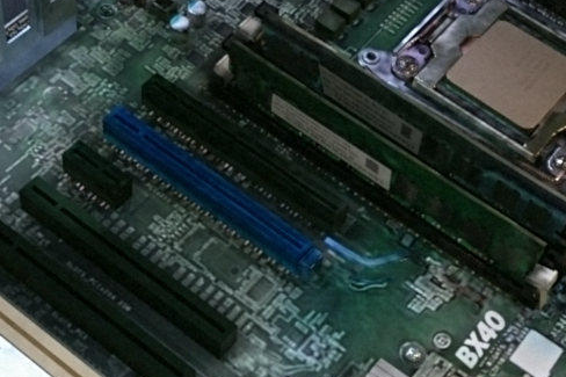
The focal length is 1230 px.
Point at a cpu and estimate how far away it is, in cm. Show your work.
Position in the image: (528, 86)
Edges: (459, 45), (565, 109)
Apparent size = sqrt((565 - 459)^2 + (109 - 45)^2) = 124 px
Actual size: about 4.9 cm
Depth = focal length * actual size / apparent size = 1230 * 4.9 / 124 = 48.6 cm
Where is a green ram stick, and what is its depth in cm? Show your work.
Position in the image: (429, 137)
Edges: (263, 31), (565, 223)
Apparent size = sqrt((565 - 263)^2 + (223 - 31)^2) = 358 px
Actual size: about 13.1 cm
Depth = focal length * actual size / apparent size = 1230 * 13.1 / 358 = 45.0 cm
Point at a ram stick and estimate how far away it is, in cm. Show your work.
Position in the image: (396, 176)
Edges: (228, 62), (535, 264)
Apparent size = sqrt((535 - 228)^2 + (264 - 62)^2) = 367 px
Actual size: about 13.2 cm
Depth = focal length * actual size / apparent size = 1230 * 13.2 / 367 = 44.2 cm
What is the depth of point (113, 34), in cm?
48.0
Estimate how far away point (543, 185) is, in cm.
41.9
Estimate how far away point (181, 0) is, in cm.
49.5
